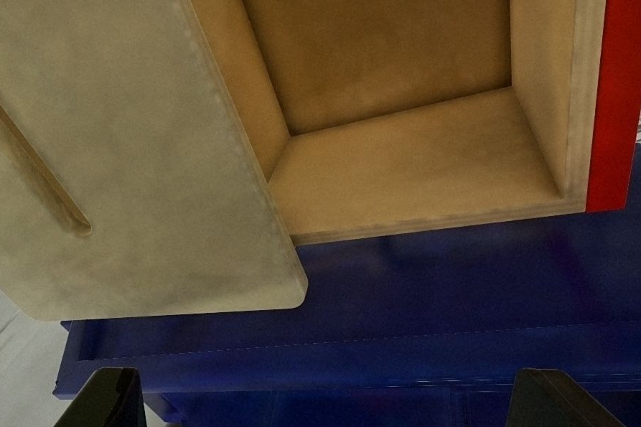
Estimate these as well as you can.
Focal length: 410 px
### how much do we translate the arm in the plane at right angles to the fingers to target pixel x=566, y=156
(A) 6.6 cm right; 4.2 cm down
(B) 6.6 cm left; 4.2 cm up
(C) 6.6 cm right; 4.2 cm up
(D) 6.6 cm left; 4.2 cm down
C

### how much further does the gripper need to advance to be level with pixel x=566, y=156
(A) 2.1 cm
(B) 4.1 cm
B

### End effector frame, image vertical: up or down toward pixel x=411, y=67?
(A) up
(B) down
A

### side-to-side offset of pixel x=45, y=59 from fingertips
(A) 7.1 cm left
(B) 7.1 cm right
A

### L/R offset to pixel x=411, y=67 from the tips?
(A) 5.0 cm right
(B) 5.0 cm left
A

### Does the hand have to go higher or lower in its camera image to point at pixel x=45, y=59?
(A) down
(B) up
B

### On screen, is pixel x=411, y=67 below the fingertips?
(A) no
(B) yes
A

